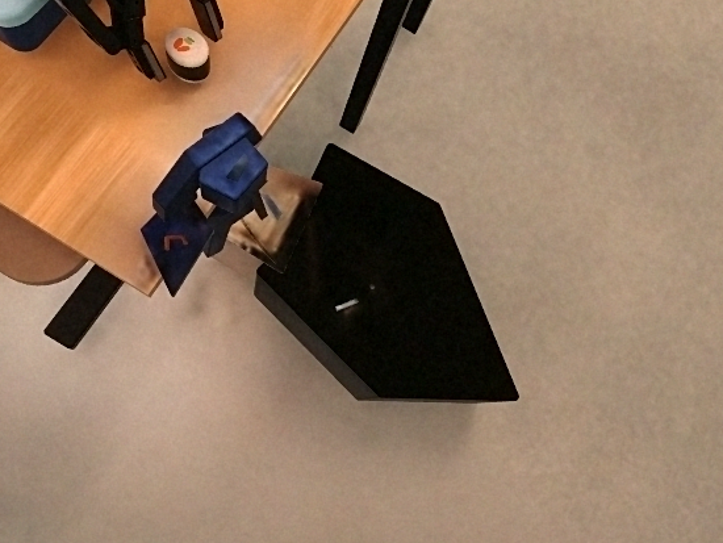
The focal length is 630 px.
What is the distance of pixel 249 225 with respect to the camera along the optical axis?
1024 millimetres

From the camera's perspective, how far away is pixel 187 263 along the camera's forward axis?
0.490 metres

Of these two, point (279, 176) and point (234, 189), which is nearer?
point (234, 189)

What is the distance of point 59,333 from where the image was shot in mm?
1066

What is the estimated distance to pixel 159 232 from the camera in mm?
491

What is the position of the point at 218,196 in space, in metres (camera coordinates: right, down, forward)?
(-0.103, -0.054, 0.455)

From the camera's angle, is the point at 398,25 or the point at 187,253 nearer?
the point at 187,253

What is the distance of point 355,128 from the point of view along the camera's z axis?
1.292 m

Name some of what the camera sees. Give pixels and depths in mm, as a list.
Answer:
- blue clamp (217, 174): 448 mm

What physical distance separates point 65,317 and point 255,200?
594 mm

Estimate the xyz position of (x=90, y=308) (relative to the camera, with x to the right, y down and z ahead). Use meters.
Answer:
(-0.468, 0.063, 1.084)

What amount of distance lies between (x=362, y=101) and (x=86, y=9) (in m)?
0.798

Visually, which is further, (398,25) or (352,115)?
(352,115)

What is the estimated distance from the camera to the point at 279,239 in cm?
102.8

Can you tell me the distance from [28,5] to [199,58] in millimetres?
121

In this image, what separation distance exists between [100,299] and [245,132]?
2.463 feet

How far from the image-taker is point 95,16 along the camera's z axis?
1.423ft

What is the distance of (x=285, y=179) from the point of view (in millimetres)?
1053
